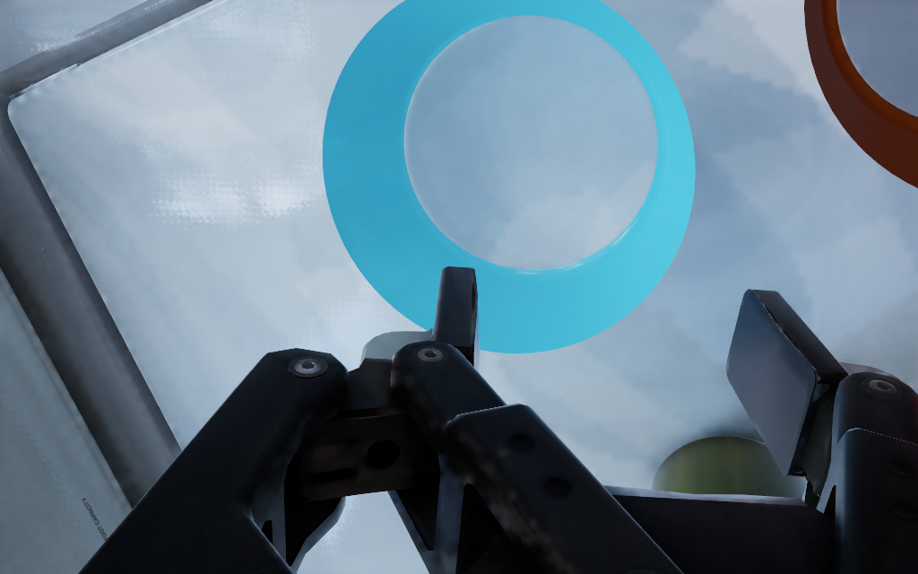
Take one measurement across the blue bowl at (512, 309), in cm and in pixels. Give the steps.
Real span ≈ 12.1 cm
Opposite edges: (323, 176), (695, 176)
Apparent span = 695 − 323 = 372 px
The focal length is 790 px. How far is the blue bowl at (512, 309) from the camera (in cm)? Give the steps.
Distance = focal length × real span / apparent span = 790 × 12.1 / 372 = 25.7 cm
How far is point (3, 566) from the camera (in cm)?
36.3
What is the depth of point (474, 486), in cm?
9.7
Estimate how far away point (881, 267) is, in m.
0.264
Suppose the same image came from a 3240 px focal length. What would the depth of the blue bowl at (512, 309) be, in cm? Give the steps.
Distance = focal length × real span / apparent span = 3240 × 12.1 / 372 = 105.4 cm
